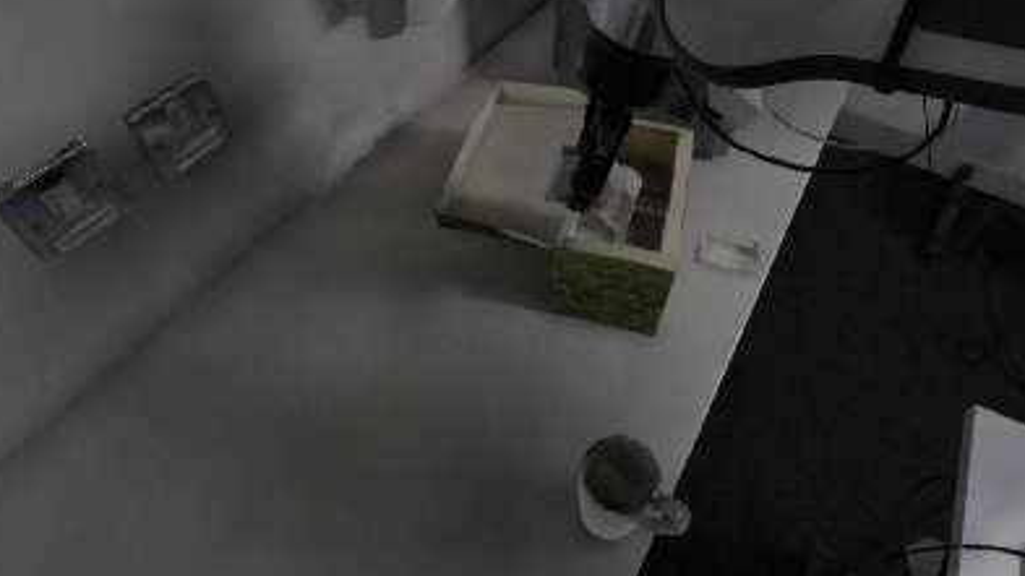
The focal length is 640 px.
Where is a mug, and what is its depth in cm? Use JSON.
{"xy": [622, 460], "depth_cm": 60.9}
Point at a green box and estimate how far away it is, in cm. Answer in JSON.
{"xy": [528, 155], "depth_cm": 79.0}
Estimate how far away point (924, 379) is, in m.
1.836
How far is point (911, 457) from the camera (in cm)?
167.7
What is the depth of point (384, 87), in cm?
90.0
